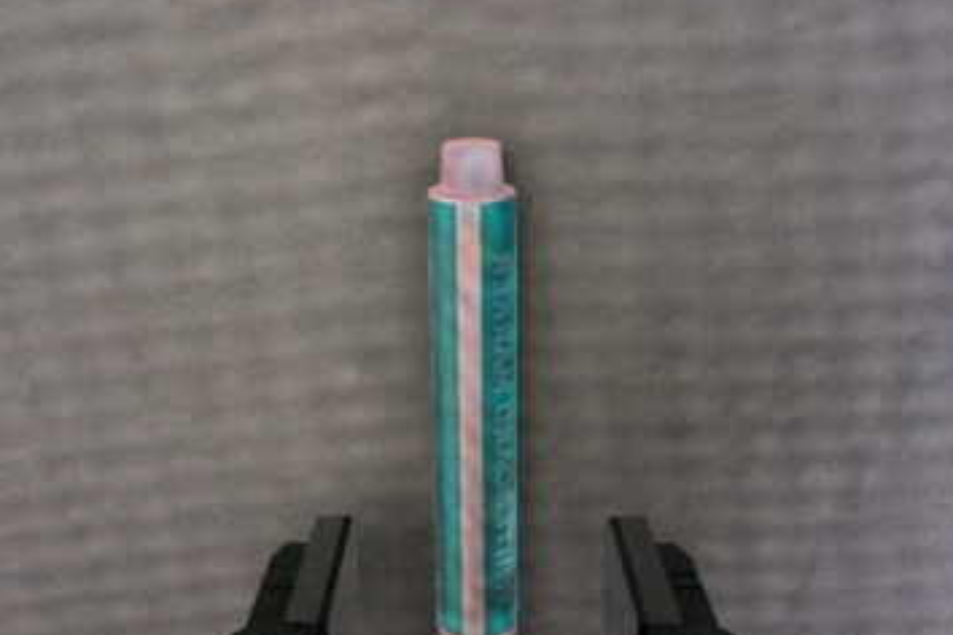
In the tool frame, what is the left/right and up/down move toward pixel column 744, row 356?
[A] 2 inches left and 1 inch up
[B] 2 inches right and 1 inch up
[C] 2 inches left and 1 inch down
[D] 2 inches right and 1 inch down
B
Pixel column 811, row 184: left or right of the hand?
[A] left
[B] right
B
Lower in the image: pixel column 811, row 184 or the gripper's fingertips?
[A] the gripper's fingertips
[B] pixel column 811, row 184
A
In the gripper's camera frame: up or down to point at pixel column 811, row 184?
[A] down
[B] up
B
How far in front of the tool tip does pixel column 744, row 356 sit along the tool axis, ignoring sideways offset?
1 inch
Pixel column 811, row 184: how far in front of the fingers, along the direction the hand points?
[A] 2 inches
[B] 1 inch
B
